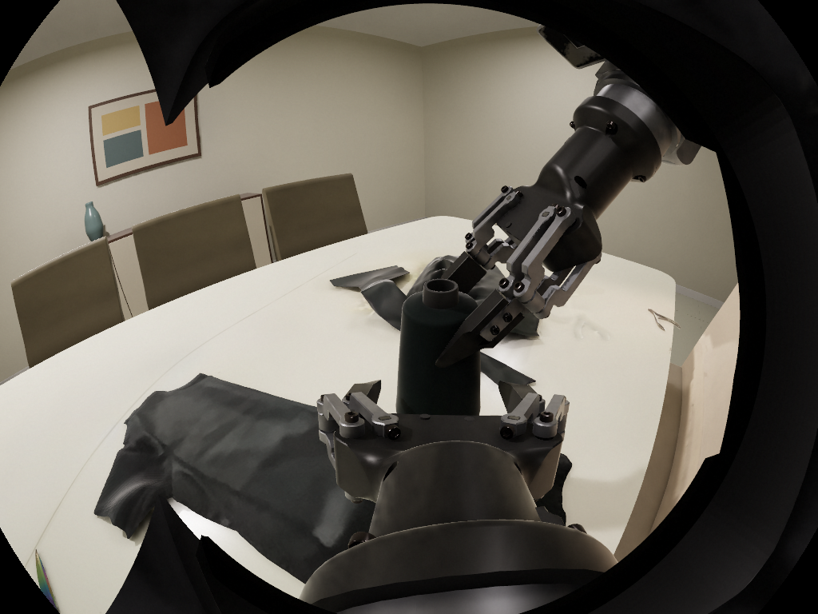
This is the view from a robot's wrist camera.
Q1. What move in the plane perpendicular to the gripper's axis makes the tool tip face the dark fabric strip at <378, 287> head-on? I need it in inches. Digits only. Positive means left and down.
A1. (+4.3, -2.8)

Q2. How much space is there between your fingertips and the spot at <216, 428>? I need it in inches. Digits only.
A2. 13.5

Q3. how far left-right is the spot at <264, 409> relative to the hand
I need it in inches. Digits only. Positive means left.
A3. +9.4

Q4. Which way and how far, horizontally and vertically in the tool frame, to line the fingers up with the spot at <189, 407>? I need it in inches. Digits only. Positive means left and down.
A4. (+14.7, +4.3)

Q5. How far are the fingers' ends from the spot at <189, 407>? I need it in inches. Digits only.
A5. 16.3

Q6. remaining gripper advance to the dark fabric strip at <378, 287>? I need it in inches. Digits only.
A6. 15.7

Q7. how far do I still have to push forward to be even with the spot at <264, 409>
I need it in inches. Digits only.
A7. 6.2

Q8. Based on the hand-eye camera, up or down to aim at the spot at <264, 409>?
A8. down

